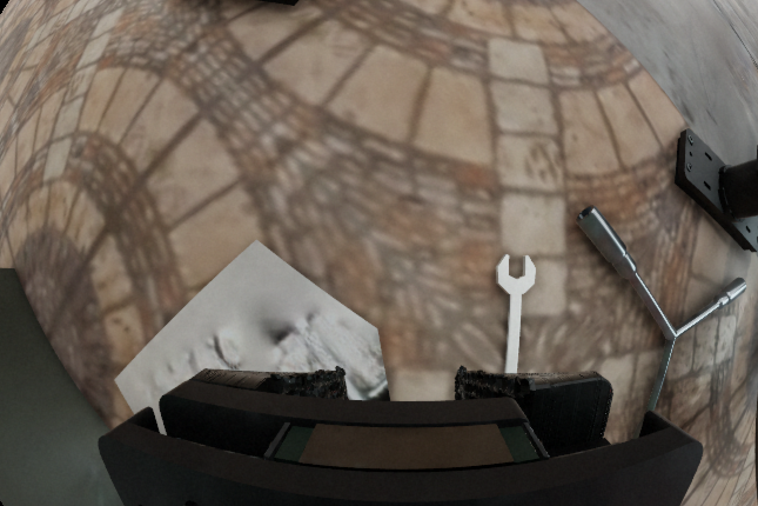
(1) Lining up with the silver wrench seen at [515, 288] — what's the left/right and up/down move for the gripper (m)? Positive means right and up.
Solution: (+0.084, +0.027)
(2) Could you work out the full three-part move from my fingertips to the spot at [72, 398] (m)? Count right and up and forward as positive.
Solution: (-0.351, -0.096, +0.053)
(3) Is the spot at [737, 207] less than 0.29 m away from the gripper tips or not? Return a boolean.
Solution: False
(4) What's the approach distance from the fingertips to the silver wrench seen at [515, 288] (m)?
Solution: 0.106
